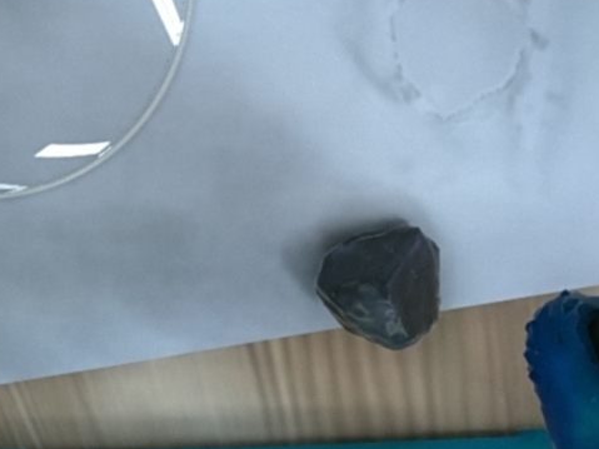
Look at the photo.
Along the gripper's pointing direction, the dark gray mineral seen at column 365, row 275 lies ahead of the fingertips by 2.3 centimeters.
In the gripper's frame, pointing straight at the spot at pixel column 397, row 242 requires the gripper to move down.
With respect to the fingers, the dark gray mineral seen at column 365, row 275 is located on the right.
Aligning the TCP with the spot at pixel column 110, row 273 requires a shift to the left.
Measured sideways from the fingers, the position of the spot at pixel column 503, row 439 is 6.0 centimeters right.
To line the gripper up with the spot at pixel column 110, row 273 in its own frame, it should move 3.4 centimeters left and 2.3 centimeters down.
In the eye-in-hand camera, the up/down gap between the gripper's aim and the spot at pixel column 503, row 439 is 6.6 centimeters down.
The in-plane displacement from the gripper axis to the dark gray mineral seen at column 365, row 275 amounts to 2.1 centimeters right and 1.4 centimeters down.
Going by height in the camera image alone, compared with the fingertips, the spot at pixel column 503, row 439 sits lower.
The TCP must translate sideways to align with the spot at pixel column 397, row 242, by 2.8 centimeters right.
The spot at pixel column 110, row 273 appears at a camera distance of 12.5 centimeters.
